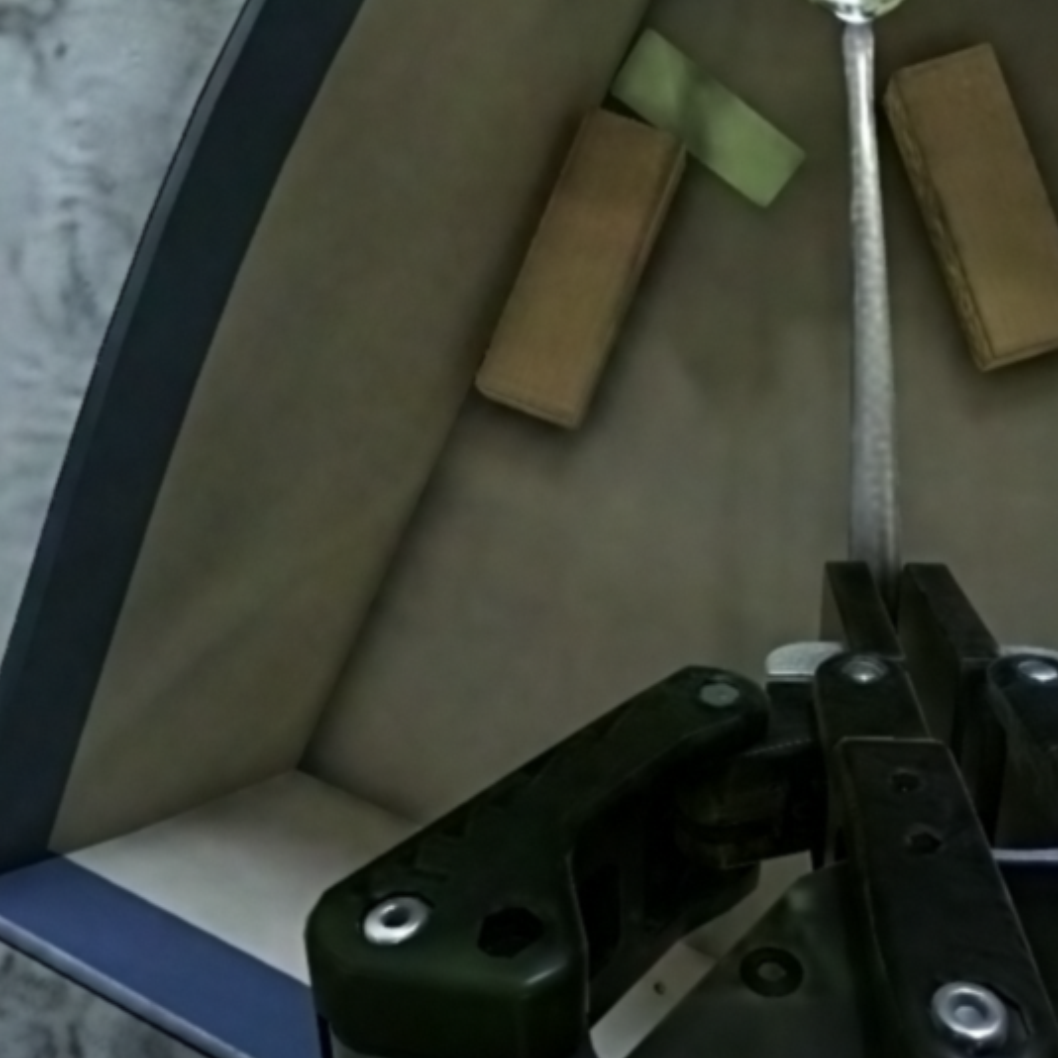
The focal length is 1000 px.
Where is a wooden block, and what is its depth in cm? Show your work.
Pixel: (551, 294)
Edges: (524, 411), (640, 122)
Size in the image = √((640 - 524)² + (411 - 122)²) = 311 px
Real size ≈ 7.7 cm
Depth = focal length × real size / size in the image = 1000 × 7.7 / 311 = 24.8 cm
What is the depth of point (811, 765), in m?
0.119
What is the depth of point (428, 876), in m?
0.087
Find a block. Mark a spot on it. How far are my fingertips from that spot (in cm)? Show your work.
Where the fingertips would meet: pixel (878, 615), depth ≈ 17.0 cm
Block: pixel (1003, 228), depth ≈ 24.1 cm
Forward = object depth - fingertip depth = 24.1 - 17.0 = 7.1 cm
Right of the fingertips ≈ 4.4 cm
Down from the fingertips ≈ -8.6 cm
Distance = √(forward² + right² + down²) = √(7.1² + 4.4² + (-8.6)²) = 12.0 cm
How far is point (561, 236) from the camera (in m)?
0.243
